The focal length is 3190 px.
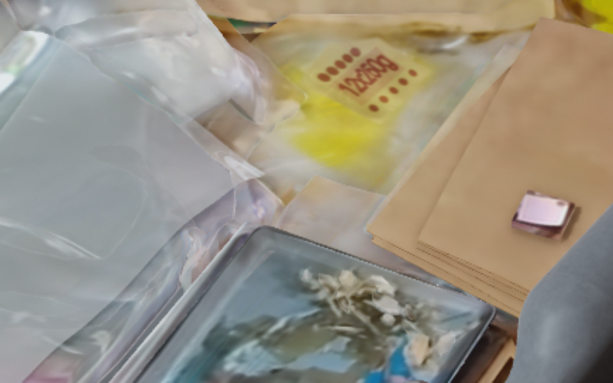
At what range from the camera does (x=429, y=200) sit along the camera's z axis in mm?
2871

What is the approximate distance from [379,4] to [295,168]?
23.3 cm

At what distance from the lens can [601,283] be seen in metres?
1.985

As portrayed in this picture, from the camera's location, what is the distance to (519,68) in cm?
298.1

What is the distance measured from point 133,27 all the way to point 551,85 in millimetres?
392

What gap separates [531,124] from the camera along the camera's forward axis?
292.9 centimetres

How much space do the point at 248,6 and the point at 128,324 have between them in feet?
1.519

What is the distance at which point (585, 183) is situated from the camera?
2873 mm

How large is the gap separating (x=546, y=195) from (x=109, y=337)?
1.384 feet

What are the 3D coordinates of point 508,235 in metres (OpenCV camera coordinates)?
(0.179, 0.039, 2.830)

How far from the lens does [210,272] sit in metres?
2.747

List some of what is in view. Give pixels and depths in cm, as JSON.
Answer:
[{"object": "small rectangular block", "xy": [536, 210], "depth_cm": 283.8}, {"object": "translucent plastic bag", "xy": [78, 138], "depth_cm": 289.5}]

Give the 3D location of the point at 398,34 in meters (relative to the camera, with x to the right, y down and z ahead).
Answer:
(0.088, -0.151, 3.070)

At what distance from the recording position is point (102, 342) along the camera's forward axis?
8.910ft

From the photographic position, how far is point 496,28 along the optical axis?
3061mm
